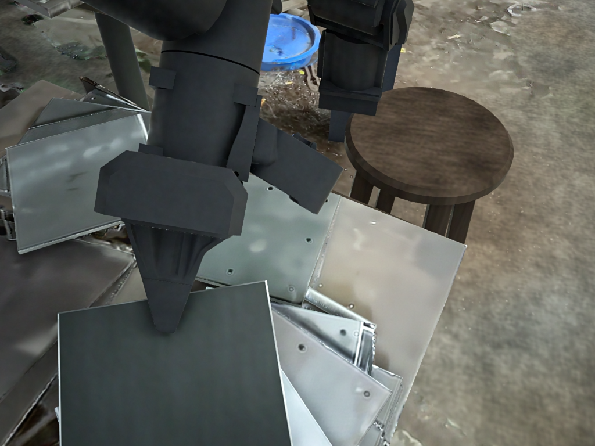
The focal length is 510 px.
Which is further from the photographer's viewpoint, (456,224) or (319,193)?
(456,224)

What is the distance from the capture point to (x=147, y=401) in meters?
0.288

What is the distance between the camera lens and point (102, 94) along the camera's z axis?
0.542m

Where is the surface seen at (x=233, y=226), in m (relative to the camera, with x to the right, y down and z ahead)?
(-0.027, 0.002, 0.217)

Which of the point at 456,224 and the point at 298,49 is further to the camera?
the point at 298,49

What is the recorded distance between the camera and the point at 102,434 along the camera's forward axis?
0.920 ft

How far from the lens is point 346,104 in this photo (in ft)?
1.762

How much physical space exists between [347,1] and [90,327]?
32.4cm

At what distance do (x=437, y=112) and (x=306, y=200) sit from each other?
2.110ft

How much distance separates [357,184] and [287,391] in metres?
0.593

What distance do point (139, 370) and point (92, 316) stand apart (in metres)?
0.043

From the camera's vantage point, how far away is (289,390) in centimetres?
31.6

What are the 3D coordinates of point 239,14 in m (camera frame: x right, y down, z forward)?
(-0.030, -0.110, 0.270)

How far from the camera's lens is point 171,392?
290 millimetres

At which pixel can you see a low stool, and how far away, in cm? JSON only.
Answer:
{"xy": [455, 156], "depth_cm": 79.2}

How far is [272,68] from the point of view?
1553 mm

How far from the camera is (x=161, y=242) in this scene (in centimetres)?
28.2

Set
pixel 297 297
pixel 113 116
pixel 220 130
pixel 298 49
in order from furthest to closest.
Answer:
pixel 298 49
pixel 113 116
pixel 297 297
pixel 220 130
